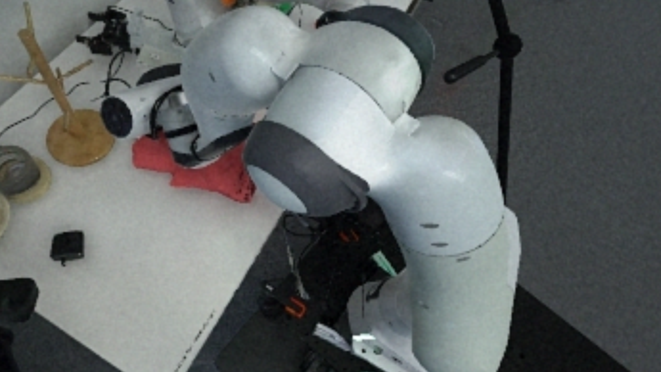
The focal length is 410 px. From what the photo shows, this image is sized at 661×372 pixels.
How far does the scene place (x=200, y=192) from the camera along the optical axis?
3.134ft

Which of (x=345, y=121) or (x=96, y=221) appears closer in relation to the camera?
(x=345, y=121)

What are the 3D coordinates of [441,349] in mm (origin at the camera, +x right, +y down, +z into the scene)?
(123, 190, 503)

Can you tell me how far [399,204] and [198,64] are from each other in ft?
0.790

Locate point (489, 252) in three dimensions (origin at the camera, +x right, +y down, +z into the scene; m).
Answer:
(0.147, 0.063, 0.423)

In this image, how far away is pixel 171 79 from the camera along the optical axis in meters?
0.621

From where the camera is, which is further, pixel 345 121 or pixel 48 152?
pixel 48 152

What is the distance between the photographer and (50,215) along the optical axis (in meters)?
0.837

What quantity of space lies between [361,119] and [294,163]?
0.068m

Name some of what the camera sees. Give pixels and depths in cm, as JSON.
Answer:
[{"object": "wooden mug tree", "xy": [85, 144], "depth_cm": 91.4}]

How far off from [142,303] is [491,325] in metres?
0.669

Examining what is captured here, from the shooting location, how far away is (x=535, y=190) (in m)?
2.173

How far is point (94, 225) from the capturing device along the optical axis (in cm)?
85.5

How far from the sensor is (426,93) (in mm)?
2285

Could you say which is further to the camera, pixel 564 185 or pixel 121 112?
pixel 564 185

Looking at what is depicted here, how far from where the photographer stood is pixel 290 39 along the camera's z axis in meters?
0.377

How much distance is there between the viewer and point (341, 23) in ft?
1.254

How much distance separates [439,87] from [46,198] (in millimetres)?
2001
